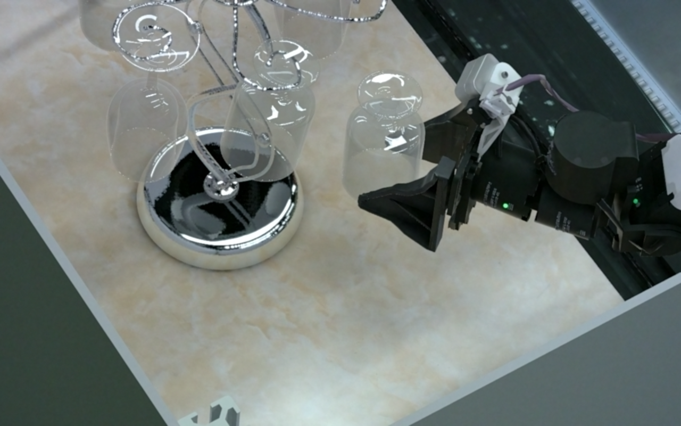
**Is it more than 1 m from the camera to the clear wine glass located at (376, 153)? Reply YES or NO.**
YES

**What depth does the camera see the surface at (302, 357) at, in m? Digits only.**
2.40

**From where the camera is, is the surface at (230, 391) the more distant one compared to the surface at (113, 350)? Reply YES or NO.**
YES

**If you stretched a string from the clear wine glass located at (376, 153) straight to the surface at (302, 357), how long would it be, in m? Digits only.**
0.23

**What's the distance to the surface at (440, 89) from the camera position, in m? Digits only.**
2.58

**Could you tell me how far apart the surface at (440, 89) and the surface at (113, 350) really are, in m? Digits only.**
1.30

